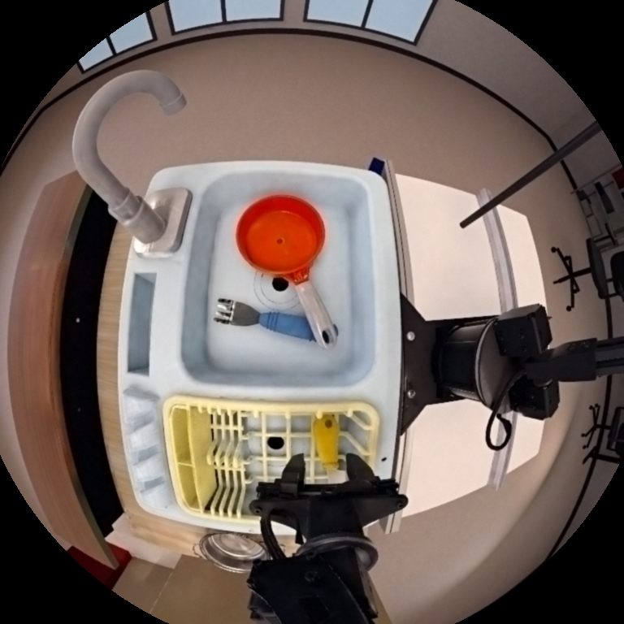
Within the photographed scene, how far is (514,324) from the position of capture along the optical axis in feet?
0.476

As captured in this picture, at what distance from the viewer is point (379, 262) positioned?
0.682 feet

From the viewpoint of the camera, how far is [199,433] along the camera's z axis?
0.176m

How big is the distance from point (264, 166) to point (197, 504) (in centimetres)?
34.8

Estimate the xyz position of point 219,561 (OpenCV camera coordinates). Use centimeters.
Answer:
(-13.6, 36.7, 18.8)

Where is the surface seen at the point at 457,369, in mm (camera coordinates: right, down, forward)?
(150, 59, 208)

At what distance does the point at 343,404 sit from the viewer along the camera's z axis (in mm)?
180

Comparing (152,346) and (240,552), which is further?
(240,552)

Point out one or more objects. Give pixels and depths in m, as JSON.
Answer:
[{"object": "yellow dish rack", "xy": [191, 441], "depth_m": 0.161}, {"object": "knife", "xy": [324, 444], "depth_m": 0.201}, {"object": "orange pan", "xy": [289, 227], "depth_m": 0.255}, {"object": "blue handled fork", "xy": [301, 322], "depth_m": 0.235}]

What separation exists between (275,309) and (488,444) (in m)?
0.258

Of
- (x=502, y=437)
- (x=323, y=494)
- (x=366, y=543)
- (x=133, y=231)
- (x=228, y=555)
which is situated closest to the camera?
(x=366, y=543)

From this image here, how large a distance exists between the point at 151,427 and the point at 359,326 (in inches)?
8.68

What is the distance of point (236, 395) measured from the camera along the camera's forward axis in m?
0.178

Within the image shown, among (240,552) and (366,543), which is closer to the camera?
(366,543)

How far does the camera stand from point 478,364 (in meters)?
0.168

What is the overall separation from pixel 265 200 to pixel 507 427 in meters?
0.359

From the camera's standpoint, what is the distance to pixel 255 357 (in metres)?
0.243

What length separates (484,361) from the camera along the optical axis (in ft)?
0.547
